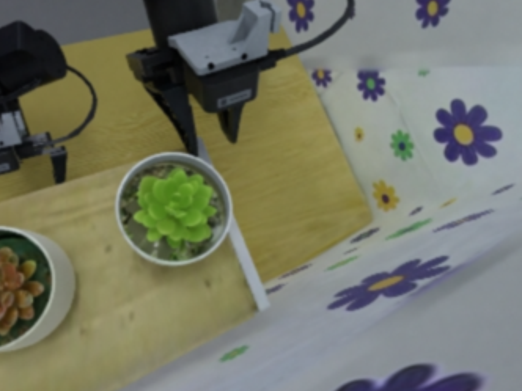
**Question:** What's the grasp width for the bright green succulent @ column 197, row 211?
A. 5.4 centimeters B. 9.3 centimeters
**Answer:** B.

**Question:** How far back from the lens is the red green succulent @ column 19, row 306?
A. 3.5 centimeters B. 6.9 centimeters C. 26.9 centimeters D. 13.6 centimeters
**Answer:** C.

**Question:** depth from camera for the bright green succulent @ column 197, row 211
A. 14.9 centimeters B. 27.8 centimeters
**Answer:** B.

